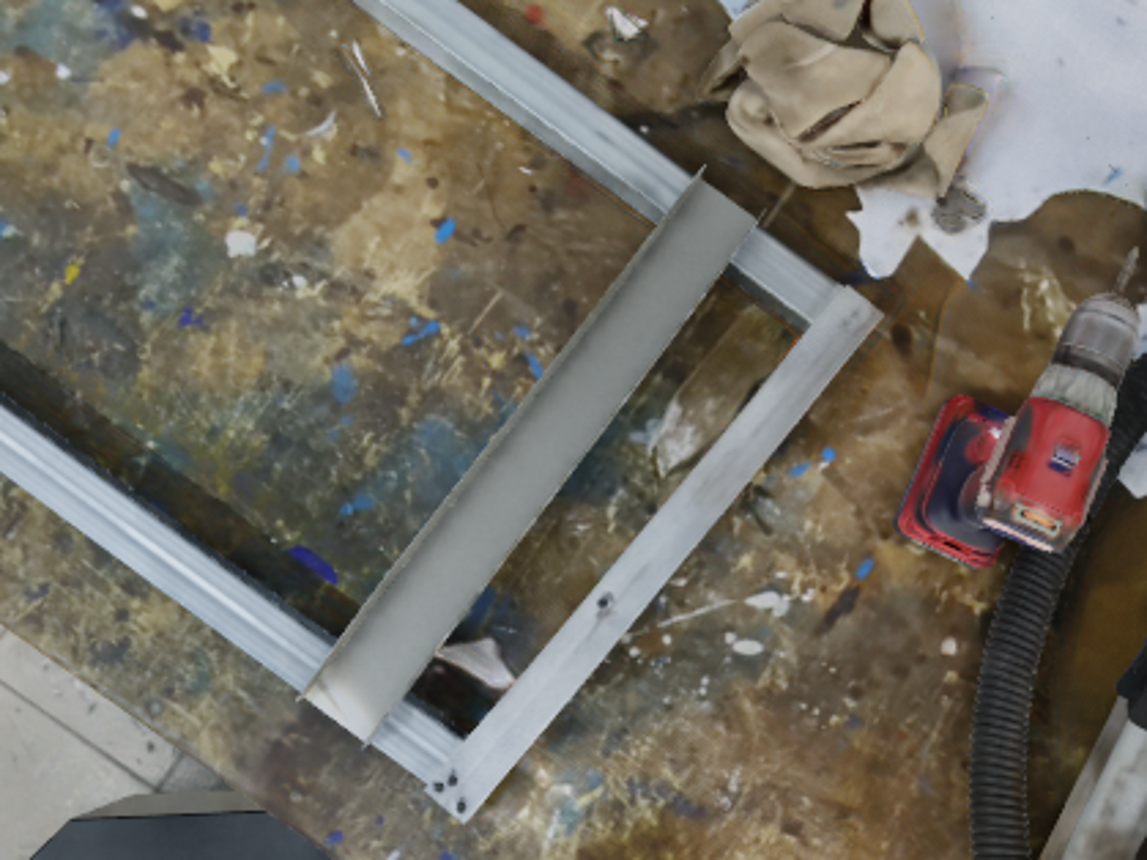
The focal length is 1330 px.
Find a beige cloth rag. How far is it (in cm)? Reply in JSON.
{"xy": [814, 56], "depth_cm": 92.8}
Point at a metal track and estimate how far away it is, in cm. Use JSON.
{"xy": [663, 286], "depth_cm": 95.0}
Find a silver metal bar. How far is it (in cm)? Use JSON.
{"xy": [655, 540], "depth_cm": 91.9}
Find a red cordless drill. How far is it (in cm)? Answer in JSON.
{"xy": [995, 472], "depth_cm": 78.3}
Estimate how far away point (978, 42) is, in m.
1.06
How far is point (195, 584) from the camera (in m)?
0.89
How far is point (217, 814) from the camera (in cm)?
163.1
